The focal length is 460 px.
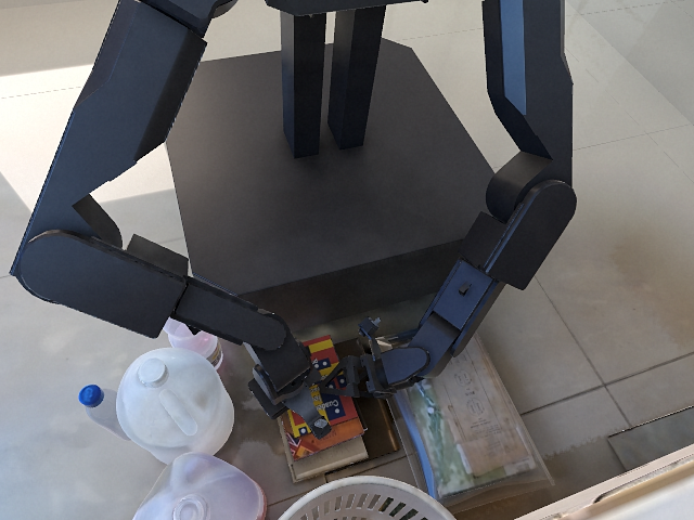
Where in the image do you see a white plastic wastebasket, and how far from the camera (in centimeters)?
(323, 495), 57.1 centimeters

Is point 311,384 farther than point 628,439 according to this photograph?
No

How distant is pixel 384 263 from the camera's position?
81.6 centimetres

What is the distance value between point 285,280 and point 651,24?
5.983 feet

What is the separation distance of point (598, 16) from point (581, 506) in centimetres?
206.7

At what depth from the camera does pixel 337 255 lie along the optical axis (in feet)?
2.606

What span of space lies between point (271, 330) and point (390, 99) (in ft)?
2.084

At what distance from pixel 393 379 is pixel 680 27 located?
6.089 feet

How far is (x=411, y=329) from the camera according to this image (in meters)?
0.987

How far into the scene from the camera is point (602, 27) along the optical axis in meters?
1.721

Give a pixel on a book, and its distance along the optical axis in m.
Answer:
(335, 434), 0.812 m

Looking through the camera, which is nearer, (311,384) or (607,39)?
(311,384)

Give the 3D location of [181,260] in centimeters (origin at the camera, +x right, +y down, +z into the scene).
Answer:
(-21.4, 0.1, 59.2)

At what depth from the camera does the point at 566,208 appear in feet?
2.242

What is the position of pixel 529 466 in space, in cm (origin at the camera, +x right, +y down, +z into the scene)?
(32.9, 37.3, 85.1)

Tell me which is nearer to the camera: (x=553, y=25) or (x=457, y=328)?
(x=553, y=25)

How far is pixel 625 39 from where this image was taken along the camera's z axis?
1.691 m

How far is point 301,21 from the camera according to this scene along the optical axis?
26.39 inches

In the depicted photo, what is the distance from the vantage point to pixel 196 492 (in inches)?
24.18
